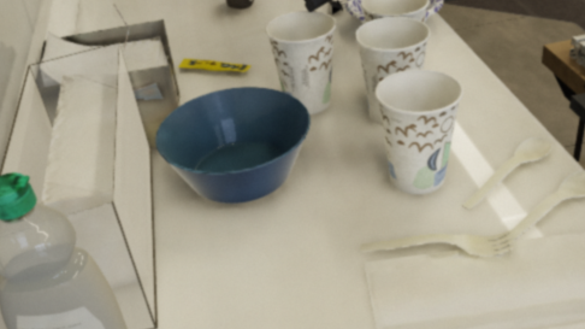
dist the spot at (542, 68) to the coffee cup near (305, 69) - 202 cm
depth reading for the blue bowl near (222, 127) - 86 cm
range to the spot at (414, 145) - 71 cm
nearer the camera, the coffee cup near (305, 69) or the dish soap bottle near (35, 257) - The dish soap bottle
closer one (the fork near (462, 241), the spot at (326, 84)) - The fork near (462, 241)
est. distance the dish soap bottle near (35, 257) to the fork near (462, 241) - 40 cm
